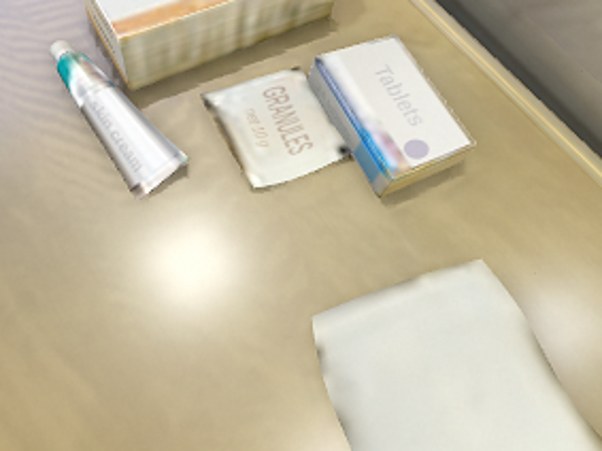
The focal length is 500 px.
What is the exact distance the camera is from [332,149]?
12.25 inches

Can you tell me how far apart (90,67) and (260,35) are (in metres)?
0.114

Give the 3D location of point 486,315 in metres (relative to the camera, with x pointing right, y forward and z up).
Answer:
(0.102, 0.284, -0.047)

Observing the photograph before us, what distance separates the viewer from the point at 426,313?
28.3cm

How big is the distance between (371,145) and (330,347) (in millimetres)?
116

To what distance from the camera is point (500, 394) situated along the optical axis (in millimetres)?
272

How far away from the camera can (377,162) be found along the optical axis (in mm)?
293

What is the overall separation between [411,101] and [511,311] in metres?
0.138

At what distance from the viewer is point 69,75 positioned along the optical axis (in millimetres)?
291

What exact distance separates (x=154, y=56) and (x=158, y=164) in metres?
0.068

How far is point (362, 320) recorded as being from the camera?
10.94 inches

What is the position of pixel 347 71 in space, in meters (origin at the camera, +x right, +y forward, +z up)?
(0.030, 0.311, 0.102)

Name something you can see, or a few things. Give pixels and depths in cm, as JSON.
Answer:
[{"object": "flat paper packet", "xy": [301, 141], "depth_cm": 30.9}, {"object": "flat white rectangle", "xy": [464, 447], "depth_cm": 26.1}]

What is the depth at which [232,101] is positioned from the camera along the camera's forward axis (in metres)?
0.312

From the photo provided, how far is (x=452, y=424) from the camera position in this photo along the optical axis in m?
0.264
